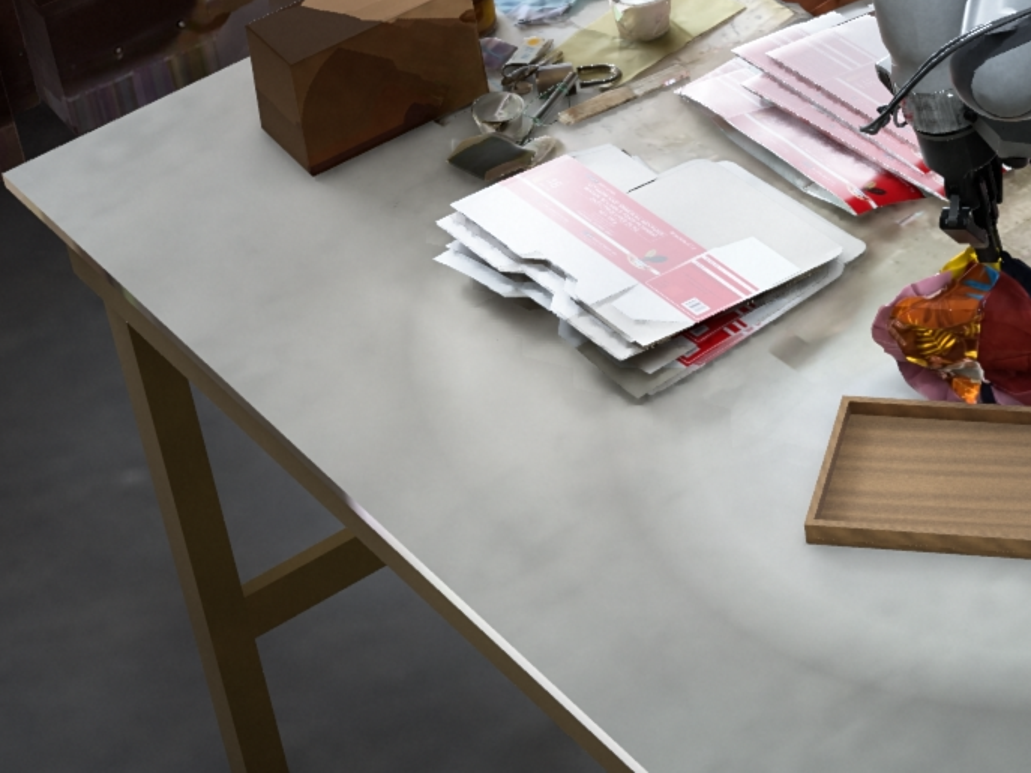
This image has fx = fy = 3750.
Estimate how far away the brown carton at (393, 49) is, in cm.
419.7
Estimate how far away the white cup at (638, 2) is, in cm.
424.2
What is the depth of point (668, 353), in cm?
377.8
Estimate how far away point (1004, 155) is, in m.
3.43
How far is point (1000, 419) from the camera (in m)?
3.66
